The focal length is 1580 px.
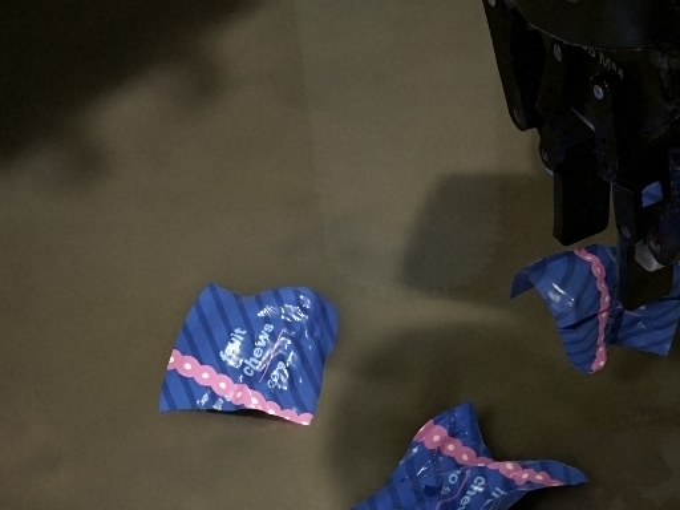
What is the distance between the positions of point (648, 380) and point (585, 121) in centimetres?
14.2

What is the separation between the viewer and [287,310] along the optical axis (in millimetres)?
679

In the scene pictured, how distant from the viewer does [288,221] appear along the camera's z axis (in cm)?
74.6

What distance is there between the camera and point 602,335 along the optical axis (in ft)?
1.976

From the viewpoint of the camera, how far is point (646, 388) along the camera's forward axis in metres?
0.647

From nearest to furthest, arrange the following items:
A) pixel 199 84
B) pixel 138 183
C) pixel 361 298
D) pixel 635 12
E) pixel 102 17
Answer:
1. pixel 635 12
2. pixel 361 298
3. pixel 138 183
4. pixel 199 84
5. pixel 102 17

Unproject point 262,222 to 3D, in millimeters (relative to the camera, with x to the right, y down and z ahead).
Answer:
(-37, -15, 748)

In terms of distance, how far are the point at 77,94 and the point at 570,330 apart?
0.353 meters

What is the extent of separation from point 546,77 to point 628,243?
0.215 ft

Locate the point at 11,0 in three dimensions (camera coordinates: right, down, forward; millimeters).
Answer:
(-190, -147, 913)

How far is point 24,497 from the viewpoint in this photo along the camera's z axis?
63.9 centimetres

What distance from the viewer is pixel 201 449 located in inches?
25.52

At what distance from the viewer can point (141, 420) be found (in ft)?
2.176

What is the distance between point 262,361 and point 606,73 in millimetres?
215

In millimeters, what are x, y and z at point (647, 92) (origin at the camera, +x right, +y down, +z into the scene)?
(99, -53, 511)

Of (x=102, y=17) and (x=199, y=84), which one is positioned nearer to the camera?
(x=199, y=84)

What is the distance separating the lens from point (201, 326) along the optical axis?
69.2cm

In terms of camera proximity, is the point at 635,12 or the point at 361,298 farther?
the point at 361,298

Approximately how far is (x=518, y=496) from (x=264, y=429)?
0.117m

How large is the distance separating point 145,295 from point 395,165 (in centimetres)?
14.0

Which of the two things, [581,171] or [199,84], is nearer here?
[581,171]

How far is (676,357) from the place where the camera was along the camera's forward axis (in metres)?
0.658

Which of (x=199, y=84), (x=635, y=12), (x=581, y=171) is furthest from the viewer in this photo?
(x=199, y=84)
